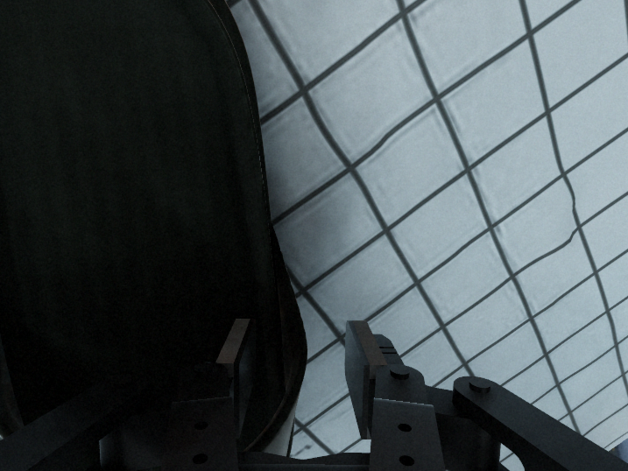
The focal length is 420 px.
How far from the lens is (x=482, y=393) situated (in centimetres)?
10.3

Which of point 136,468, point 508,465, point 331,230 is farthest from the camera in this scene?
point 508,465

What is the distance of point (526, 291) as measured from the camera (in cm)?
24.1

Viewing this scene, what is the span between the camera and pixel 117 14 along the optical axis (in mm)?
112

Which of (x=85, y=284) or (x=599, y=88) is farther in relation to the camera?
(x=599, y=88)

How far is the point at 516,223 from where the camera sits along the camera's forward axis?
0.218m

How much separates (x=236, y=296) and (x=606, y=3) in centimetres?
19.7

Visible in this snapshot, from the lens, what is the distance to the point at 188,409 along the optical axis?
0.084 metres

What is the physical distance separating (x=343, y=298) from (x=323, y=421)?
8.2 centimetres

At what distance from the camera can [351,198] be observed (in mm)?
179

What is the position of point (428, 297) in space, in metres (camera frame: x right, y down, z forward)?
(0.059, 0.031, 0.220)

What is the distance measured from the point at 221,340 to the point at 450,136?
12.6 centimetres

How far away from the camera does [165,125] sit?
0.130 m

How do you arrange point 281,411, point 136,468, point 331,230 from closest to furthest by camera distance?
point 136,468, point 281,411, point 331,230

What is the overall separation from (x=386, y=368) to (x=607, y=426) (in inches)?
12.85

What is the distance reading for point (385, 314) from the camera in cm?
21.6

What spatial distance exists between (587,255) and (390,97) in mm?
161

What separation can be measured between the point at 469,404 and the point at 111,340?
129 millimetres

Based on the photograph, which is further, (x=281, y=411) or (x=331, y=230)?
(x=331, y=230)

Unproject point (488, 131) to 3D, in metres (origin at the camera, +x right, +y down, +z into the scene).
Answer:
(0.077, -0.047, 0.187)

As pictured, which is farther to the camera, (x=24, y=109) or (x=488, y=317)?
(x=488, y=317)

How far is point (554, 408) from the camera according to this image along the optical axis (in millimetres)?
305

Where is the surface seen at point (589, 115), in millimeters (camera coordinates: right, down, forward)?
(131, -58, 201)
